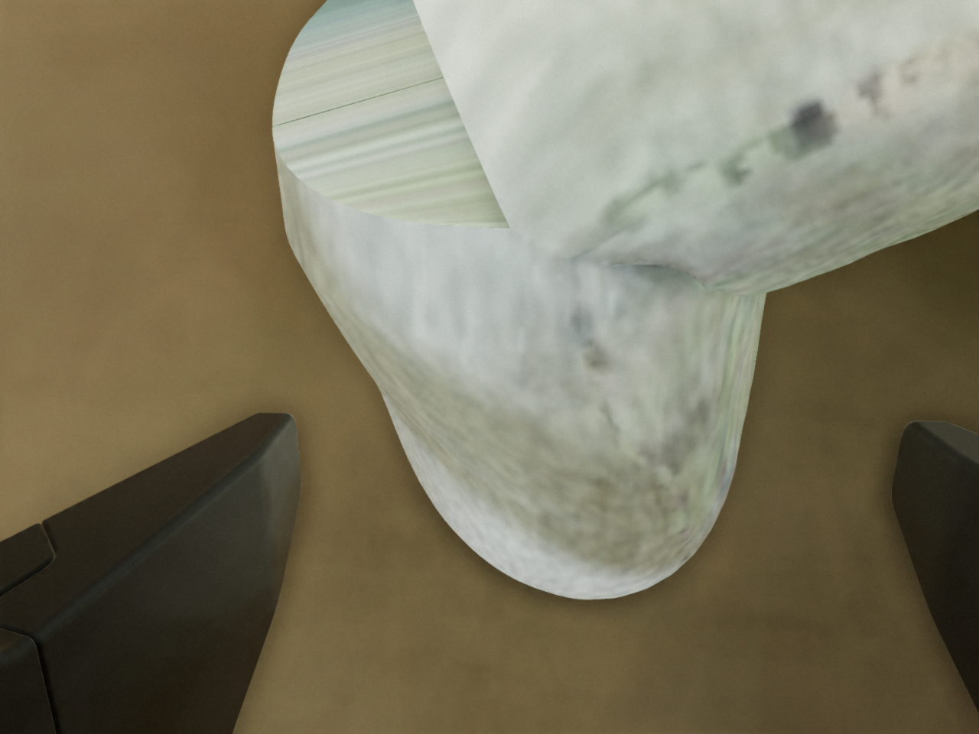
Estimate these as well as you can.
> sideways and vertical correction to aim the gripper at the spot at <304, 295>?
Approximately 1.6 inches to the left and 0.2 inches up.
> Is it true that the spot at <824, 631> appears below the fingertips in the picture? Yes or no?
Yes.
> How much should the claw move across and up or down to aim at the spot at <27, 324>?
Approximately 3.3 inches to the left and 0.0 inches up.
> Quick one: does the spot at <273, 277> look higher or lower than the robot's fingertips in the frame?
In the frame, the spot at <273, 277> appears higher than the robot's fingertips.
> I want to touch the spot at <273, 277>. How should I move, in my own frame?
1.8 inches to the left, 0.3 inches up and 1.7 inches forward, gripper frame.
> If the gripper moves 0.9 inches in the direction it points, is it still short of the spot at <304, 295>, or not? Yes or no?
Yes.
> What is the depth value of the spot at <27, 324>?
About 5.9 inches.
